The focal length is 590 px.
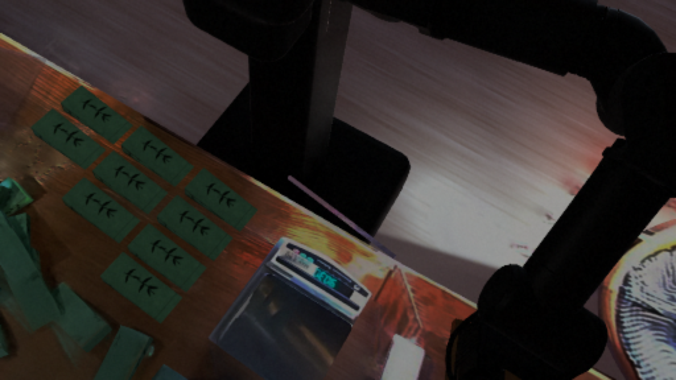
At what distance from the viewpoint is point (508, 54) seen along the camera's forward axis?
2.079 ft

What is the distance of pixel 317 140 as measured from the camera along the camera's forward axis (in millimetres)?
1443

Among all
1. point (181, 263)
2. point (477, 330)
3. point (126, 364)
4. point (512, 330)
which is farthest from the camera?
point (181, 263)

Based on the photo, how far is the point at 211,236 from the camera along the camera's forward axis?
1100 millimetres

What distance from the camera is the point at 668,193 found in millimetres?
593

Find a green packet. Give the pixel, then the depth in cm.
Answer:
(200,186), 112.5 cm

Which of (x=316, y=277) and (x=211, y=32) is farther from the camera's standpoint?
(x=316, y=277)

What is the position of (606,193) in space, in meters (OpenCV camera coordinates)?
(0.274, 0.003, 0.602)

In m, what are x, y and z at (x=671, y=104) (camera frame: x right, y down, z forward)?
(0.308, -0.079, 0.545)

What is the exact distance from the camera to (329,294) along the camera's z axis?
103.0 cm

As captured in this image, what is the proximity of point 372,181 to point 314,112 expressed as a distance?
0.47 m

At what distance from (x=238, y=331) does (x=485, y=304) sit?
47.1cm

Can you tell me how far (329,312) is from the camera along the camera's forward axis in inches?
39.51

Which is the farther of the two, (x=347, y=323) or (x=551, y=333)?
(x=347, y=323)

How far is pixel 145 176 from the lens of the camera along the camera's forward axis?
1.14 metres

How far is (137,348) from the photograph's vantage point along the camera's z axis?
0.97 m

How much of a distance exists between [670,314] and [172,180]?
1232 mm

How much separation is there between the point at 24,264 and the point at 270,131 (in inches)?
23.01

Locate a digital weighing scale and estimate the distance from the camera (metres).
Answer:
[281, 337], 0.975 metres
